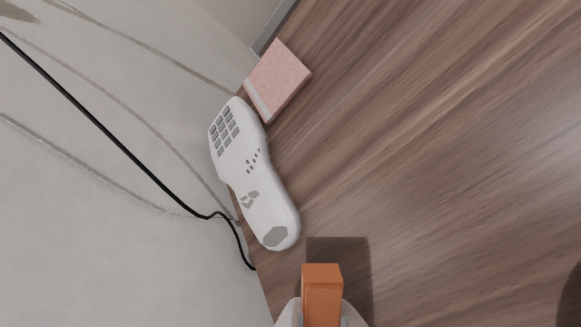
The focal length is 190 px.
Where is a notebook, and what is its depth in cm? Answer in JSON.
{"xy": [290, 78], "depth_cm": 20.6}
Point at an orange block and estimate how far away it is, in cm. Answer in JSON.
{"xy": [320, 311], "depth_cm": 7.4}
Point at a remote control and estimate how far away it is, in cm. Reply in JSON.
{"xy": [250, 143], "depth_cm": 20.8}
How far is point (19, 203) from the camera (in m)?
0.126
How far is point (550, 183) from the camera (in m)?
0.095
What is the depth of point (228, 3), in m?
1.197
